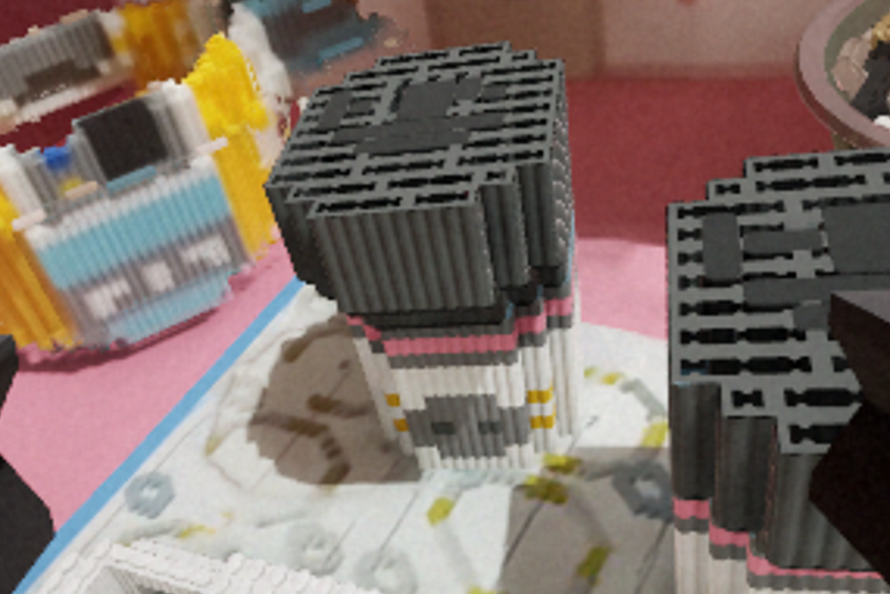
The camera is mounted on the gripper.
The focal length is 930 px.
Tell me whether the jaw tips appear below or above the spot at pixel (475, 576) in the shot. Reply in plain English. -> In the shot, the jaw tips are above the spot at pixel (475, 576).
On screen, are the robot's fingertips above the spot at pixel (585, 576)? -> Yes.
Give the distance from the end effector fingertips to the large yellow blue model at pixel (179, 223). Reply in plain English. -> About 256 mm straight-line.
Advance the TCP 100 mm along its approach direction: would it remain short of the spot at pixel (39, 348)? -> Yes.
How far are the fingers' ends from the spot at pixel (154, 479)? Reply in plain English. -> 210 mm in a straight line.
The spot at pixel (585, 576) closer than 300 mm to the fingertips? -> Yes.
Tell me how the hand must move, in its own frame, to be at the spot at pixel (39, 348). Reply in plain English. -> In the end effector's frame, the offset from the fingertips to the spot at pixel (39, 348) is 143 mm to the left, 68 mm down and 244 mm forward.
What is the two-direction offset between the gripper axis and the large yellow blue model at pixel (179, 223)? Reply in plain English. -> The gripper should go 84 mm to the left and 21 mm down.
